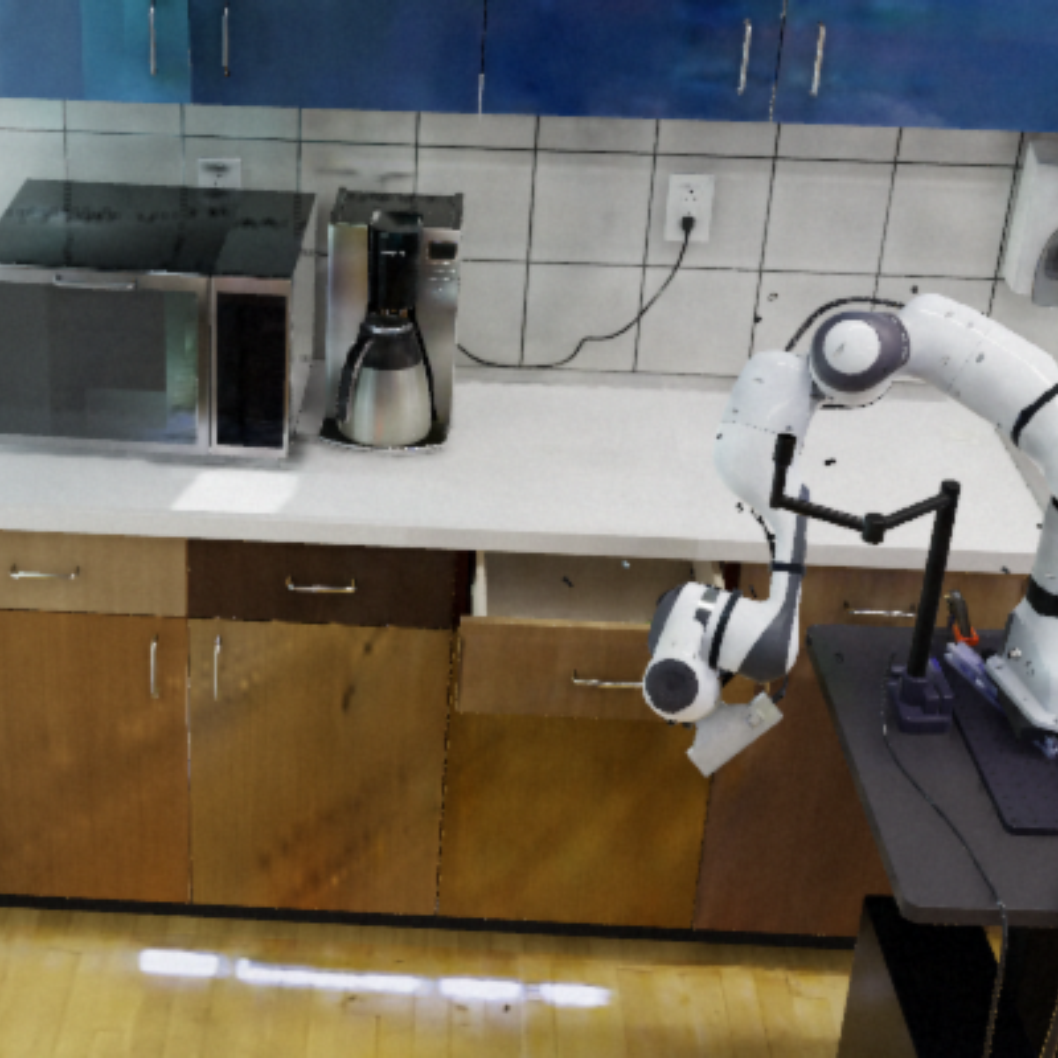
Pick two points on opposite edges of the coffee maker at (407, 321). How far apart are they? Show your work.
Actual size ≈ 21.4 cm
Edge pixels: (325, 318), (457, 324)
Size in the image = √((457 − 325)² + (324 − 318)²) = 132 px
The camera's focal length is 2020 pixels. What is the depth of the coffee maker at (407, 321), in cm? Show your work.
Distance from the camera = focal length × actual size ÷ size in the image = 2020 × 21.4 ÷ 132 = 327.5 cm
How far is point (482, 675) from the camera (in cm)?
295.6
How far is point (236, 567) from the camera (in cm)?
317.1
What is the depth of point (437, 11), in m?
2.98
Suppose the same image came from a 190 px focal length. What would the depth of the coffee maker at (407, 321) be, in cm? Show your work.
Distance from the camera = focal length × actual size ÷ size in the image = 190 × 21.4 ÷ 132 = 30.8 cm
